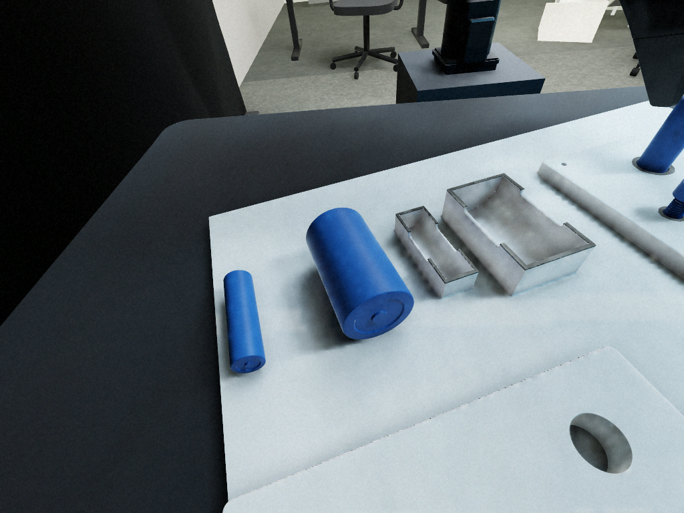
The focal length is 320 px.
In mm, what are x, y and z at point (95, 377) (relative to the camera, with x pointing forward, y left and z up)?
(151, 118, -58)

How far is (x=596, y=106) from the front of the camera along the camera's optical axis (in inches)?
11.43

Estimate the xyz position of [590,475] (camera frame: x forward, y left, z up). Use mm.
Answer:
(95, -75, -66)

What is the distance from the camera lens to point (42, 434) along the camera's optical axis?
13.5 centimetres

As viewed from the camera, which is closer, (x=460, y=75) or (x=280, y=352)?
(x=280, y=352)

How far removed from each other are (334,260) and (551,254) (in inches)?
4.51

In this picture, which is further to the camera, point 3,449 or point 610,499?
point 3,449

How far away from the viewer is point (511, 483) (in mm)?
95

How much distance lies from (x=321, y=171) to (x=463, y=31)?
0.816 ft

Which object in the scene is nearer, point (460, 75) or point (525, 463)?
point (525, 463)

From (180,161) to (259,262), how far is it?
166 millimetres

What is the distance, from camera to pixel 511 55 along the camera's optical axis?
40.2 cm

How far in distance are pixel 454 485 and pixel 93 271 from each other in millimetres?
225

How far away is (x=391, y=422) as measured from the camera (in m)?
0.12

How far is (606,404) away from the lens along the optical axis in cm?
10.8

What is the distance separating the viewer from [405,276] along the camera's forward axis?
0.553 feet

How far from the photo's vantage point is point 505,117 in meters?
0.29

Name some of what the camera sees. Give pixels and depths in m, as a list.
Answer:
- large blue cylinder (330, 238): 0.147 m
- thin blue rod (242, 328): 0.138 m
